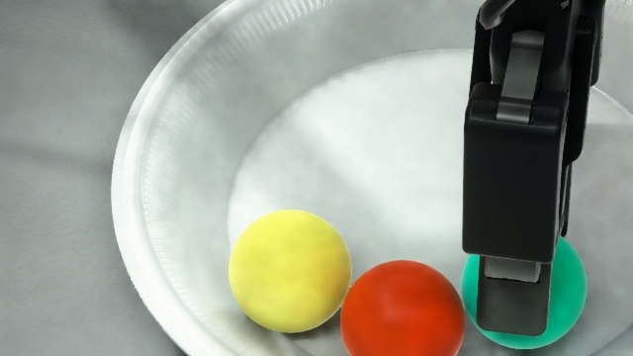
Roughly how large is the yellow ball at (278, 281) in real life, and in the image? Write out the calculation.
Physical size ≈ 3.9 cm
Endpoints: (246, 314), (333, 227)
Apparent size = sqrt((333 - 246)^2 + (314 - 227)^2) = 123 px
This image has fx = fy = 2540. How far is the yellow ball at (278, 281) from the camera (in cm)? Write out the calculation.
Distance = focal length * physical size / apparent size = 2540 * 3.9 / 123 = 80.5 cm
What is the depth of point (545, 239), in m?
0.734
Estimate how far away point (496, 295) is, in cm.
78.3
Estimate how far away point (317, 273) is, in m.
0.803
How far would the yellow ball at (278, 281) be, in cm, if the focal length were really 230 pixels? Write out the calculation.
Distance = focal length * physical size / apparent size = 230 * 3.9 / 123 = 7.3 cm
